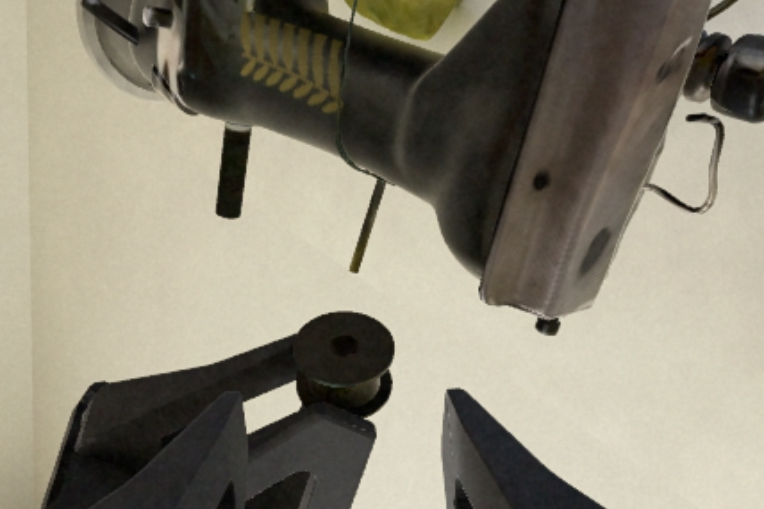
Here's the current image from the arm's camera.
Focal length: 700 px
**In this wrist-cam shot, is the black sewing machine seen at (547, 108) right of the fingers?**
Yes

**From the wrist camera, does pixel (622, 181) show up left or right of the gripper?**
right

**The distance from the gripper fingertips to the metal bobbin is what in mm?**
18

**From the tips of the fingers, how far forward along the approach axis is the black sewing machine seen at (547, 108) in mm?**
118

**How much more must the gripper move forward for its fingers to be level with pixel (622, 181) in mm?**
122

